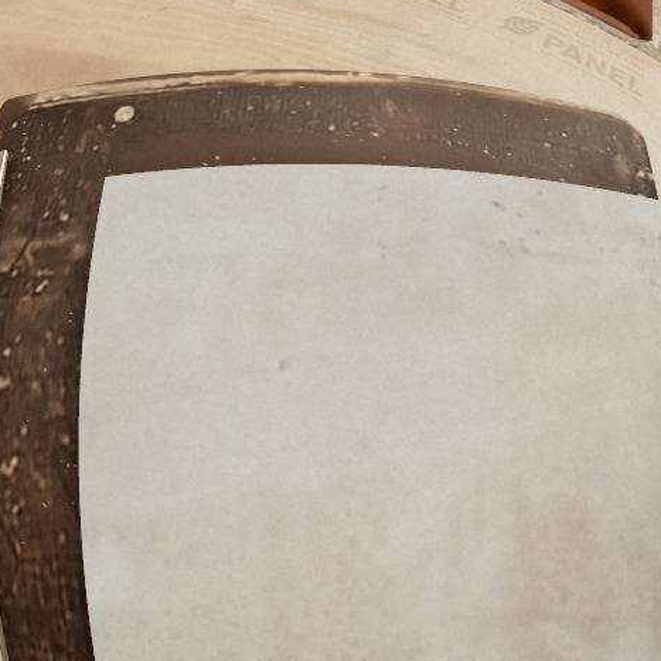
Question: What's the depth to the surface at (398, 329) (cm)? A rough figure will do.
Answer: It's about 17 cm away.

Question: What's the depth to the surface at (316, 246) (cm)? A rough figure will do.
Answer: It's about 17 cm away.

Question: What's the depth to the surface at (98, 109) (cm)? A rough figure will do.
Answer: It's about 21 cm away.

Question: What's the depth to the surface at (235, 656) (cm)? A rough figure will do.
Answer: It's about 14 cm away.

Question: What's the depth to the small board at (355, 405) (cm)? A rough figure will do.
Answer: It's about 16 cm away.

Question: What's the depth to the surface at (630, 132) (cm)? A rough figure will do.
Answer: It's about 22 cm away.

